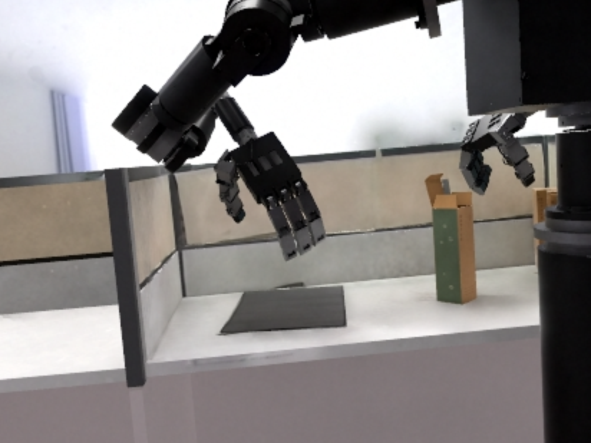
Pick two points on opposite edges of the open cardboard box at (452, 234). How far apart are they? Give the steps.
True size ≈ 23.5 cm
Edge pixels: (449, 195), (459, 303)
Size in the image = √((459 − 449)² + (303 − 195)²) = 108 px
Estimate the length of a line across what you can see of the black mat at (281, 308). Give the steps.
True size ≈ 25.6 cm
Edge pixels: (232, 311), (345, 306)
Size in the image = √((345 − 232)² + (311 − 306)²) = 113 px
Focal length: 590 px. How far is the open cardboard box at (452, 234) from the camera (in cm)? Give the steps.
Distance from the camera = focal length × true size ÷ size in the image = 590 × 23.5 ÷ 108 = 128.4 cm
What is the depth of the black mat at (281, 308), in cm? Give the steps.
Distance from the camera = focal length × true size ÷ size in the image = 590 × 25.6 ÷ 113 = 133.7 cm
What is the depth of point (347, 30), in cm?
78.5
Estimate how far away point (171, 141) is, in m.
1.011
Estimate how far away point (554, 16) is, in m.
0.681
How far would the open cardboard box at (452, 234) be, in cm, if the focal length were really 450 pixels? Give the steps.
Distance from the camera = focal length × true size ÷ size in the image = 450 × 23.5 ÷ 108 = 97.9 cm
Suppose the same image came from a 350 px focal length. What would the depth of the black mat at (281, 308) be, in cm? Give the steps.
Distance from the camera = focal length × true size ÷ size in the image = 350 × 25.6 ÷ 113 = 79.3 cm
